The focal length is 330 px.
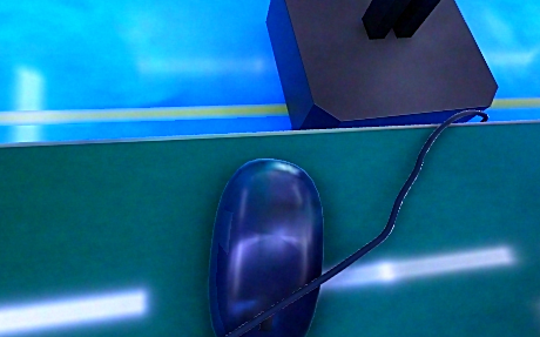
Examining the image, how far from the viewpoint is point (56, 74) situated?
3.396 feet

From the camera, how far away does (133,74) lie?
42.71 inches

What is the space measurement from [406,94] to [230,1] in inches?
30.42

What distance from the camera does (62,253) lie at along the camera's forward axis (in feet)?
0.608

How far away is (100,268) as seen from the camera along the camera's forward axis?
18.6cm

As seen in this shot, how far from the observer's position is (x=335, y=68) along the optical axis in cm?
93.4

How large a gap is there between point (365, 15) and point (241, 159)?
3.115ft

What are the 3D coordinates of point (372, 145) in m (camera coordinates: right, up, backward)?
(0.077, 0.018, -0.249)

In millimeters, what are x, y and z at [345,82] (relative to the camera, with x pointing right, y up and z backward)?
(211, 239, -922)

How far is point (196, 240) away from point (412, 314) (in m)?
0.144

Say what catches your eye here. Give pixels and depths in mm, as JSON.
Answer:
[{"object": "black cable", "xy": [350, 262], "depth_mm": 178}, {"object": "dark computer mouse", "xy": [284, 249], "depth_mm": 172}]

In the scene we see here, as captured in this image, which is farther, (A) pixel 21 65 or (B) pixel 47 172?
(A) pixel 21 65

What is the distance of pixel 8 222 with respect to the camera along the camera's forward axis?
0.186 meters

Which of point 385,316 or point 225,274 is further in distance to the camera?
point 385,316

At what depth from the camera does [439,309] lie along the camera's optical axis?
0.703ft

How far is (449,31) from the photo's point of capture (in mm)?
1072

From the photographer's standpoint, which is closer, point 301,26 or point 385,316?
point 385,316

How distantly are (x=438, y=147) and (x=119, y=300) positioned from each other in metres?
0.247
